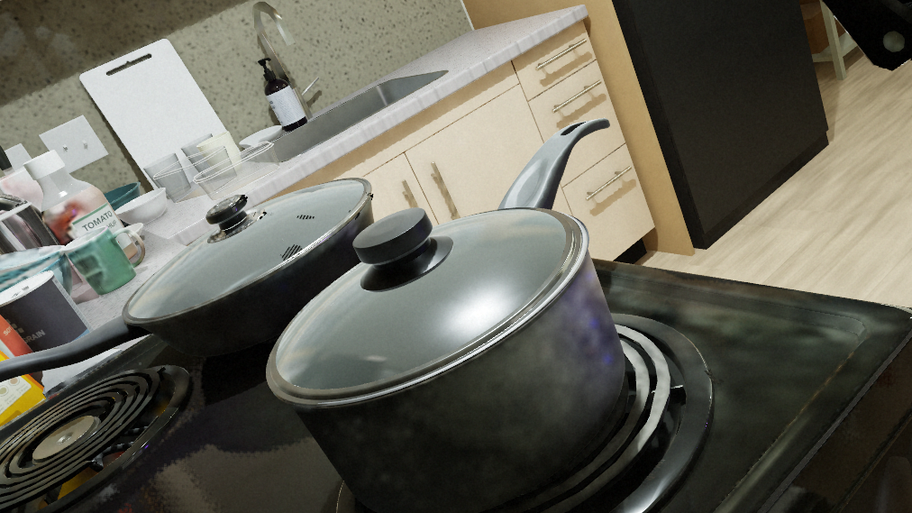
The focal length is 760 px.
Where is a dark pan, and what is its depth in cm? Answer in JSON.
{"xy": [528, 425], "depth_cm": 37.0}
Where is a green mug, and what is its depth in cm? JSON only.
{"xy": [105, 252], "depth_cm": 134.8}
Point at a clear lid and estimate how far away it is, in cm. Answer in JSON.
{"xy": [350, 334], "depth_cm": 38.4}
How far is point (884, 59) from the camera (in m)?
0.178
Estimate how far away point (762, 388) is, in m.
0.408
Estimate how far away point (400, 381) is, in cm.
34.8
